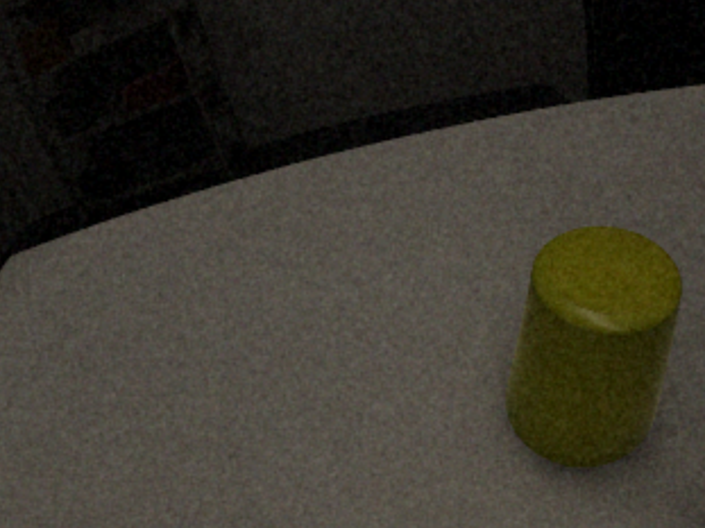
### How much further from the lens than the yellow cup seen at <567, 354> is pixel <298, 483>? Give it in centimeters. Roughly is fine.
6 cm

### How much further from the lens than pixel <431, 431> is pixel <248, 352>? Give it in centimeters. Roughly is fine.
7 cm

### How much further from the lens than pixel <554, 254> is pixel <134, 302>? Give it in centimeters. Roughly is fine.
19 cm

